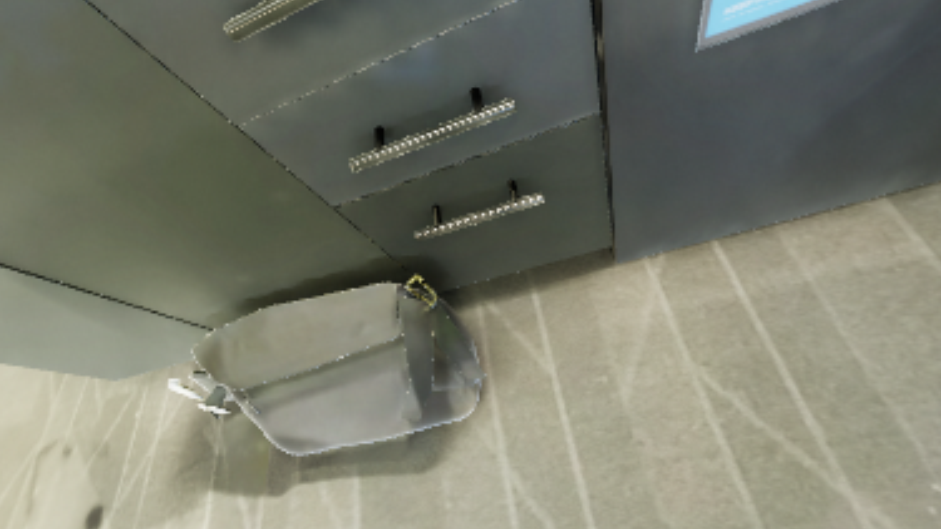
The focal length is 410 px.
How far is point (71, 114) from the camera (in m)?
0.33
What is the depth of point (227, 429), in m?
0.88
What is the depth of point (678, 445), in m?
0.57
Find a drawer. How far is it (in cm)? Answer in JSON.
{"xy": [533, 211], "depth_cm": 52.8}
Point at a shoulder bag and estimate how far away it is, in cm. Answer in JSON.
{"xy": [264, 364], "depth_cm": 62.2}
